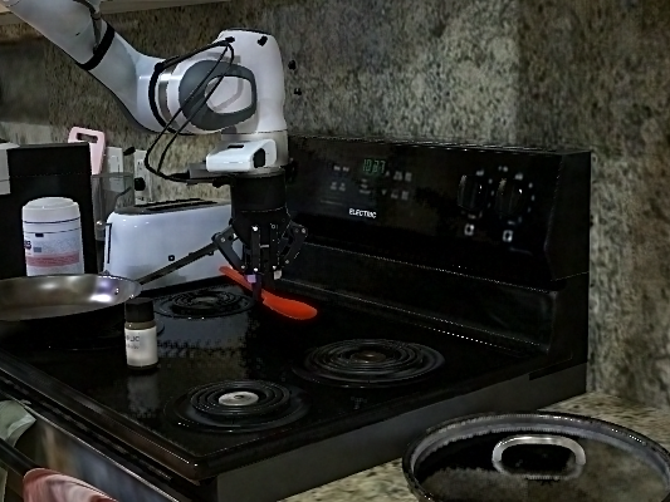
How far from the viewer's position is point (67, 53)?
1.269 metres

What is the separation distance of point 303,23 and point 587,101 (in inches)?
25.03

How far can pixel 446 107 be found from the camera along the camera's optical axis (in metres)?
1.602

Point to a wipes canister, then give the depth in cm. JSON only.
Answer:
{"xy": [42, 216], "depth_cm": 191.4}

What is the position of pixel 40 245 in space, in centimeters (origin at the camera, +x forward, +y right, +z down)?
(192.5, -55.1, -1.1)

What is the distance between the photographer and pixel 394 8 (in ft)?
5.454

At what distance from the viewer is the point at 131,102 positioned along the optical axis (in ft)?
4.352

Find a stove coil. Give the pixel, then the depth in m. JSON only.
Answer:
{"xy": [184, 304], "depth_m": 1.726}

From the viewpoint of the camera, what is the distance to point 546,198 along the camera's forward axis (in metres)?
1.371

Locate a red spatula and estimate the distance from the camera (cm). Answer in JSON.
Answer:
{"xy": [285, 306], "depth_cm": 133.3}

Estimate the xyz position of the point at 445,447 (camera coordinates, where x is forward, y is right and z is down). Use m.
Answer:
(1.225, 0.131, 0.233)

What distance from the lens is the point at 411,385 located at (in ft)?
4.315

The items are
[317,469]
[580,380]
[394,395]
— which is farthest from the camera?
[580,380]

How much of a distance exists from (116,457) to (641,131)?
0.776 metres

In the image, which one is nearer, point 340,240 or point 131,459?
point 131,459

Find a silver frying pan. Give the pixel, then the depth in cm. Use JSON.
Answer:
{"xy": [27, 309], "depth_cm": 170.7}

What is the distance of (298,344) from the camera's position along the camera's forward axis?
1512mm

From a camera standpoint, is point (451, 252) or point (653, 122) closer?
point (653, 122)

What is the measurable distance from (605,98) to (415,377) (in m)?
0.446

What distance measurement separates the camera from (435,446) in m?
1.238

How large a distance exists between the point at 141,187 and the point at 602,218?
1.266 m
